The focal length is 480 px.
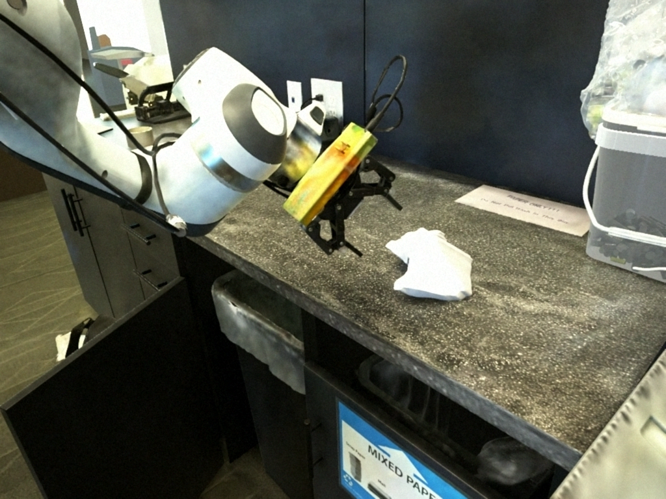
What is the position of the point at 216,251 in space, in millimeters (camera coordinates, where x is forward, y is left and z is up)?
(947, 230, -4)

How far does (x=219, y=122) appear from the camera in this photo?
0.480 metres

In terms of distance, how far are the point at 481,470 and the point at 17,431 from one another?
2.534 feet

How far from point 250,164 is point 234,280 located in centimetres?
75.1

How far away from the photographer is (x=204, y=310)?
1237 mm

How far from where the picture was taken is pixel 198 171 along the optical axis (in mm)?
499

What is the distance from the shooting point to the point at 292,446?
47.62 inches

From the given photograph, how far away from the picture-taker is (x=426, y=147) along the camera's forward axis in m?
1.262

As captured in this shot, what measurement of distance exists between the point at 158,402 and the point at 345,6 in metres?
1.125

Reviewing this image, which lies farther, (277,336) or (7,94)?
(277,336)

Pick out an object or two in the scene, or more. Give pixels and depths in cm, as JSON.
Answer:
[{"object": "cabinet door", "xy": [152, 366], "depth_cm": 111.1}, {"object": "flat paper", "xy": [485, 199], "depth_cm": 106.3}, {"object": "crumpled white paper", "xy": [447, 271], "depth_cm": 73.8}, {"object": "drawer", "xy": [149, 273], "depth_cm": 135.9}]

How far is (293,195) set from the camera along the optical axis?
585 mm

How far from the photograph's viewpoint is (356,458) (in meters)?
0.843

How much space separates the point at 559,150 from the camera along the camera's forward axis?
1016mm

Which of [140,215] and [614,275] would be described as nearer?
[614,275]

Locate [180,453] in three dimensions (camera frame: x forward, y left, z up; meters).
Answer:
(1.265, 0.401, -0.536)

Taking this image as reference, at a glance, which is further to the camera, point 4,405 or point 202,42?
point 202,42

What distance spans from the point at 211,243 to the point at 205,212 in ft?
1.418
